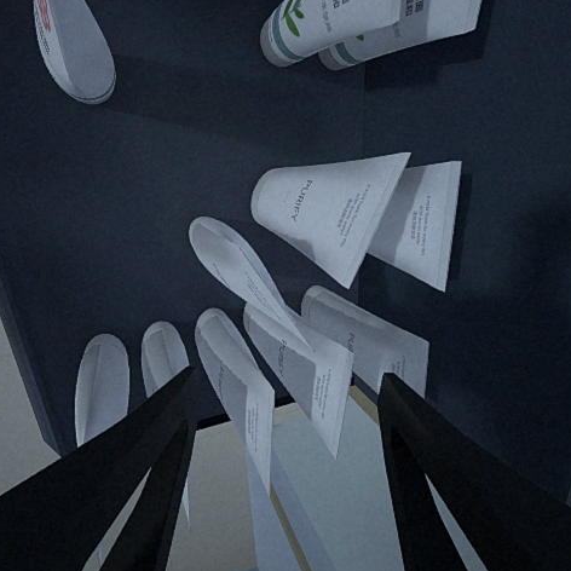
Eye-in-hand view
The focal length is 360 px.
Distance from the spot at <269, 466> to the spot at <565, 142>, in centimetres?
Approximately 24.8 cm.

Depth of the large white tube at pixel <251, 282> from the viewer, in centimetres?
Approximately 19.7 cm.

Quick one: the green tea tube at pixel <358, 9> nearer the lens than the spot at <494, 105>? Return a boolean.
True

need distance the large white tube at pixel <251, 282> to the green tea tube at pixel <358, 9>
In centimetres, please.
Approximately 15.8 cm.

